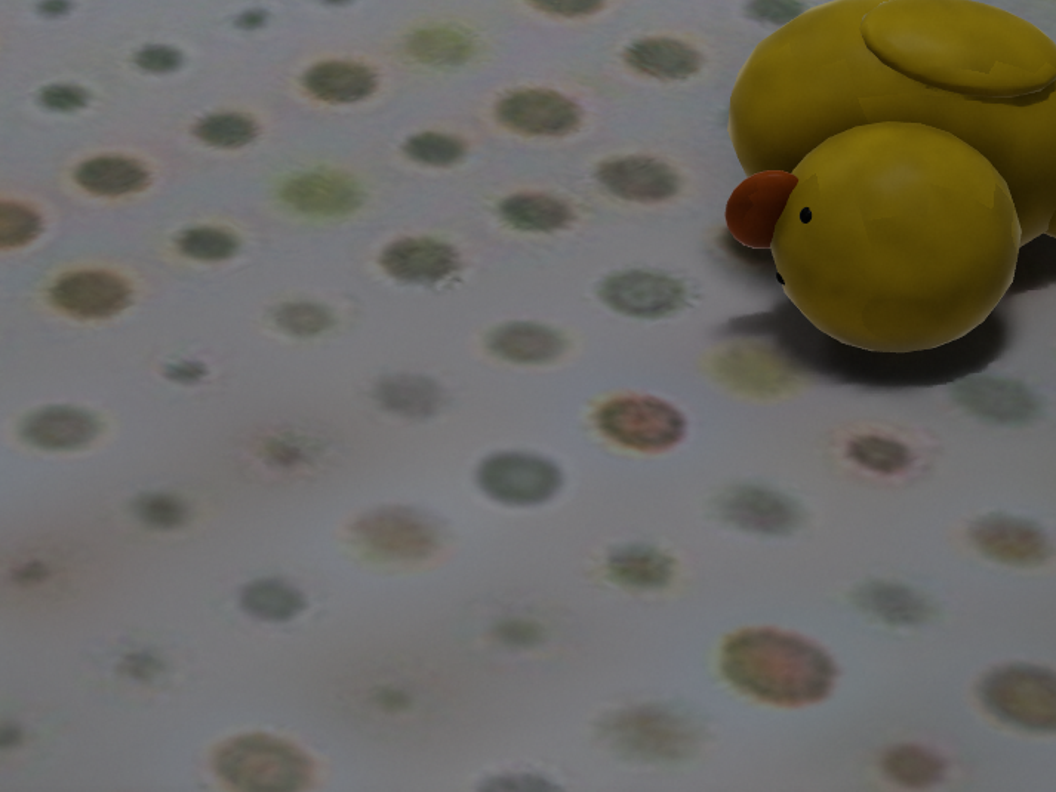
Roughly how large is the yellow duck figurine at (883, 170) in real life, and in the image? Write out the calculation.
Real span ≈ 3.5 cm
Opposite edges: (775, 263), (1045, 34)
Span in the image = √((1045 − 775)² + (263 − 34)²) = 354 px
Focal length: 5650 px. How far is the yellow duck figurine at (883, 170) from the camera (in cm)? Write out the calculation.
Distance = focal length × real span / span in the image = 5650 × 3.5 / 354 = 55.9 cm
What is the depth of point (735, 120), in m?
0.56
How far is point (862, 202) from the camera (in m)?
0.54
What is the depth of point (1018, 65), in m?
0.55
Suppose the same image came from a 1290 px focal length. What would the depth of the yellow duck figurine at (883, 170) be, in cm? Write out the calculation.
Distance = focal length × real span / span in the image = 1290 × 3.5 / 354 = 12.8 cm
